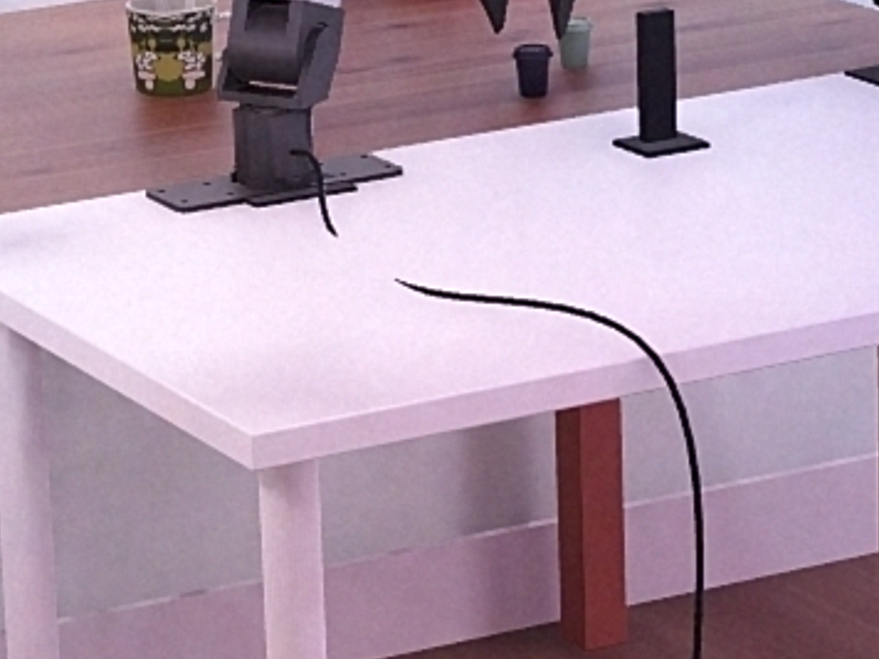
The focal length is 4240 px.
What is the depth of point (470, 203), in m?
3.261
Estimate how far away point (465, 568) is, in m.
4.447
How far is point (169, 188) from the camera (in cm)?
332.4
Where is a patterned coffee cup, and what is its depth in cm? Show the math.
Location: (183, 28)
Edge pixels: (130, 45), (217, 45)
Apparent span = 217 - 130 = 87 px
True span: about 7.6 cm
Distance = focal length * true span / apparent span = 4240 * 7.6 / 87 = 370.4 cm
